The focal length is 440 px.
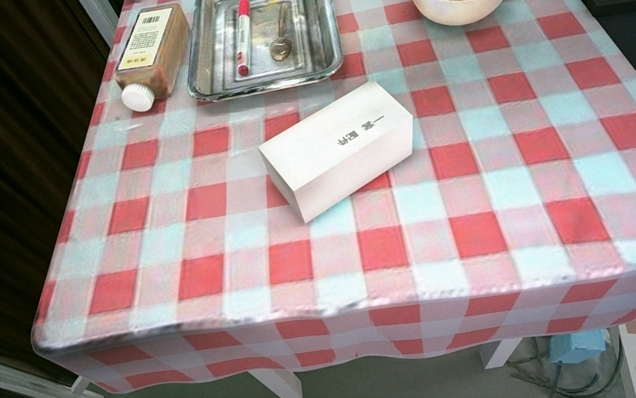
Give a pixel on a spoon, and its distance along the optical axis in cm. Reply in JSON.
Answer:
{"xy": [284, 46], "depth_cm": 55.5}

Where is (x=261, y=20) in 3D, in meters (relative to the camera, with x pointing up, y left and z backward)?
(0.241, 0.076, -0.598)

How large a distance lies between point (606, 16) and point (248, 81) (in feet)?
1.398

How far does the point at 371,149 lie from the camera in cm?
38.8

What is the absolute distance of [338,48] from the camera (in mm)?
502

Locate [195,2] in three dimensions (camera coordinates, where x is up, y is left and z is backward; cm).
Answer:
(26.8, 16.7, -60.6)

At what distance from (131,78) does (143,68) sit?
1.7 centimetres

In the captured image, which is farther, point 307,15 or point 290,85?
point 307,15

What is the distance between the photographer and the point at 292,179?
372 mm

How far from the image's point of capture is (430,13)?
50.7 cm

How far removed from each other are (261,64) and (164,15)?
149 mm

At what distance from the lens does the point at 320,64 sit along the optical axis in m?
0.528

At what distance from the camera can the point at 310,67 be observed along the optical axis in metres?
0.526

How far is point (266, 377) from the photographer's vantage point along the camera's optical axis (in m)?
0.808

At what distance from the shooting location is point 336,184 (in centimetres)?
39.4

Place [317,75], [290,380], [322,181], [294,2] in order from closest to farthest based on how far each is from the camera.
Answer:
[322,181]
[317,75]
[294,2]
[290,380]

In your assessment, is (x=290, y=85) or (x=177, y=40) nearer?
(x=290, y=85)

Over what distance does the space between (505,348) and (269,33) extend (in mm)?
710

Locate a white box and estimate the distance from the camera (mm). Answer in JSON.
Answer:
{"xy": [353, 149], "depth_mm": 379}
